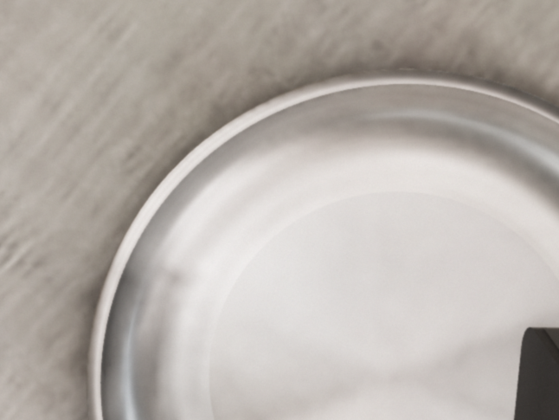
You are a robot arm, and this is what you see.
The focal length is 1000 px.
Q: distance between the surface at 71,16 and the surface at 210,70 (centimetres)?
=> 3.5
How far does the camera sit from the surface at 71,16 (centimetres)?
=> 22.9
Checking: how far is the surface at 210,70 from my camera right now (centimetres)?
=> 23.0
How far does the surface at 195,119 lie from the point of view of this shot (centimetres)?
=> 23.0
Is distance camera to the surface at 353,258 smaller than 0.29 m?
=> yes
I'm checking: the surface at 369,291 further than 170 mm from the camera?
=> yes
